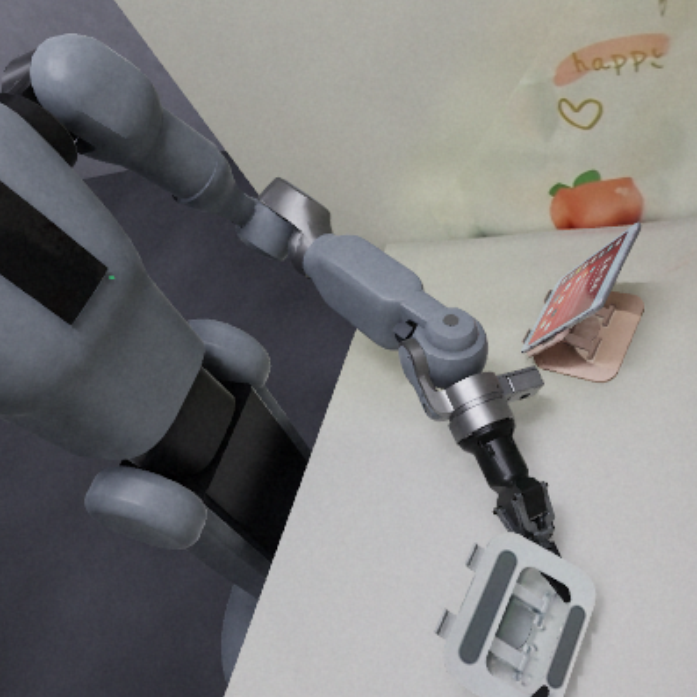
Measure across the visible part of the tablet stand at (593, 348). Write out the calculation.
Real size ≈ 13.7 cm
Endpoints: (559, 373), (642, 313)
Size in pixels = √((642 - 559)² + (373 - 313)²) = 102 px
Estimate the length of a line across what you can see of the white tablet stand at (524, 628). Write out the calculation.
Real size ≈ 11.6 cm
Endpoints: (463, 601), (577, 652)
Size in pixels = √((577 - 463)² + (652 - 601)²) = 125 px
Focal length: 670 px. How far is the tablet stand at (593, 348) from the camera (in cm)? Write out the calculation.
Distance from the camera = focal length · real size / size in pixels = 670 · 13.7 / 102 = 90.0 cm
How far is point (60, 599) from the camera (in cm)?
197.4
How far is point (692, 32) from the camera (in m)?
0.761
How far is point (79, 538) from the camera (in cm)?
210.0
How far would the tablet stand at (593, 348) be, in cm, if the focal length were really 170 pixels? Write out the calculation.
Distance from the camera = focal length · real size / size in pixels = 170 · 13.7 / 102 = 22.8 cm
